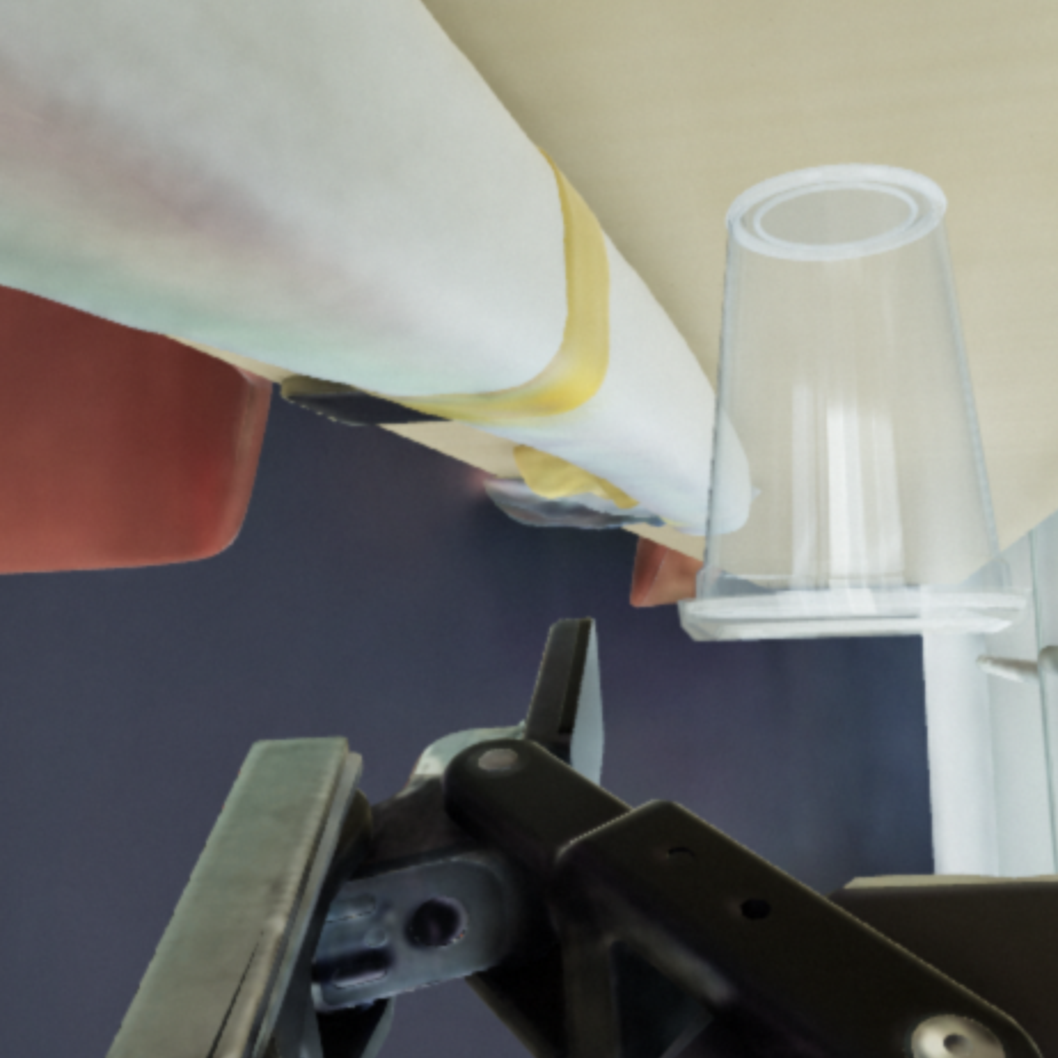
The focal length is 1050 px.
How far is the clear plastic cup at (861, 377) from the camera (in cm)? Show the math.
Real span ≈ 6.8 cm
Endpoints: (716, 383), (970, 373)
Span in pixels = sqrt((970 - 716)^2 + (383 - 373)^2) = 254 px
Depth = focal length * real span / span in pixels = 1050 * 6.8 / 254 = 28.1 cm
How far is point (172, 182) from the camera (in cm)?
10.2
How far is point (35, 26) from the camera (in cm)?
8.2
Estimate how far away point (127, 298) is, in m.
0.134
